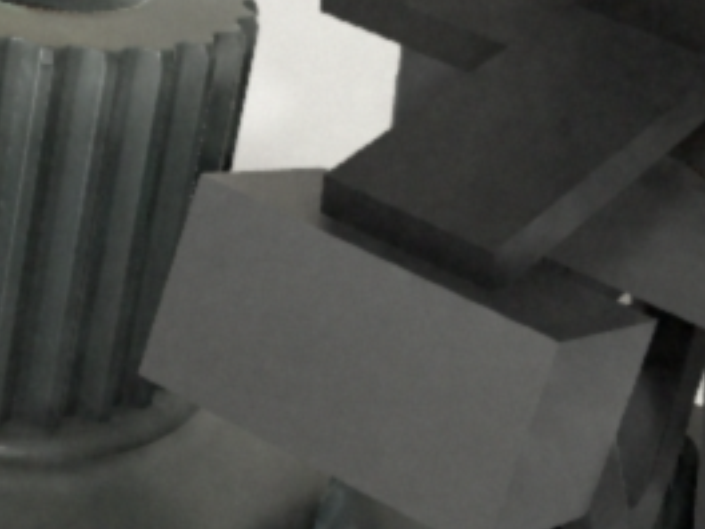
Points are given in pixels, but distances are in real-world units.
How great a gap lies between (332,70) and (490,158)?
803 millimetres

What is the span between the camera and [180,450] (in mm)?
358

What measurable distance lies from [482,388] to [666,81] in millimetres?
50

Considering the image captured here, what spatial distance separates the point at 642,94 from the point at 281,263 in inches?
1.82

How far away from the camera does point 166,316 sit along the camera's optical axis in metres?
0.23

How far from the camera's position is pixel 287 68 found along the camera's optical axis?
1.03 m

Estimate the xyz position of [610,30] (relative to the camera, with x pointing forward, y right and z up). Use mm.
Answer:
(254, 29, 26)

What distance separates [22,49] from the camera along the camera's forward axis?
320 mm

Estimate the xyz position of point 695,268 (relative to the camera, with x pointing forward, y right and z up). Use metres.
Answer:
(0.280, 0.042, 0.000)

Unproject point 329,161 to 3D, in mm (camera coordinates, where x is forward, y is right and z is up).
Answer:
(1045, -10, 47)

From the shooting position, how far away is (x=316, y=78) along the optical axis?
40.66 inches

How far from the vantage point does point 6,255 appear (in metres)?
0.33

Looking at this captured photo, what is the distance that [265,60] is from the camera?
1036 mm

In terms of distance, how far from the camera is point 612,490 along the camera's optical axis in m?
0.33

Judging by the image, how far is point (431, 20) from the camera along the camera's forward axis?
284mm
